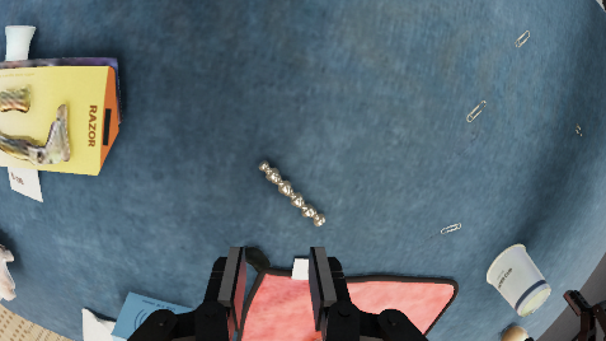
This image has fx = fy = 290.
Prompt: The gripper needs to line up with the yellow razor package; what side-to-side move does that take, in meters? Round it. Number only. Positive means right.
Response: -0.22

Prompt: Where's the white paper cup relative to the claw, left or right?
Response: right

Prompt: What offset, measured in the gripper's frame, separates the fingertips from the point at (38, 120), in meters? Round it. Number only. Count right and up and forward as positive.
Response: -0.22, 0.06, 0.10

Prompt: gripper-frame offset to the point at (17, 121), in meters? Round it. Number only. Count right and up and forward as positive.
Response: -0.25, 0.07, 0.09

